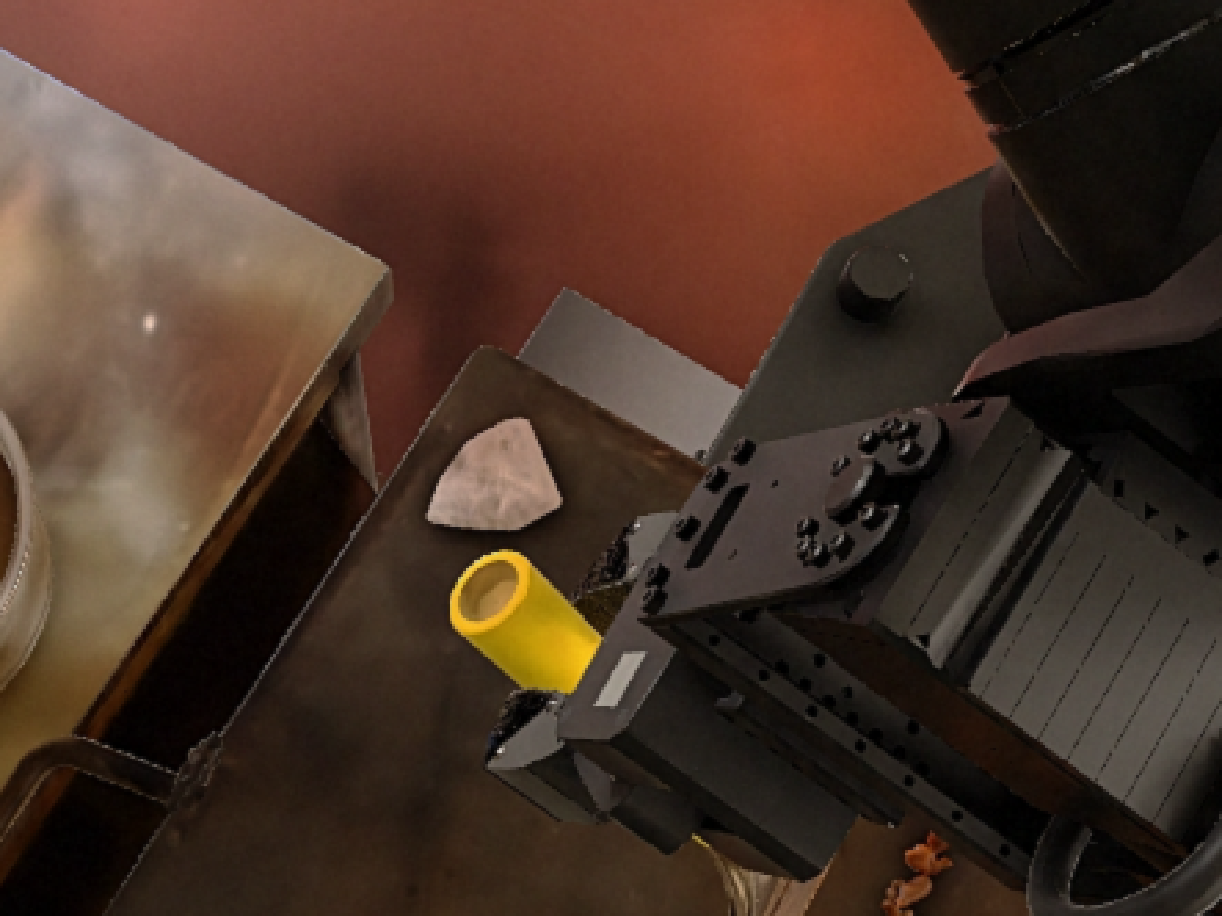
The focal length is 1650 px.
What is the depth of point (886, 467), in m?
0.264
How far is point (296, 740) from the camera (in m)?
0.683
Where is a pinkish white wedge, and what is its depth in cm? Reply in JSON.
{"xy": [508, 486], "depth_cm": 71.4}
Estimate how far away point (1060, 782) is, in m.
0.254
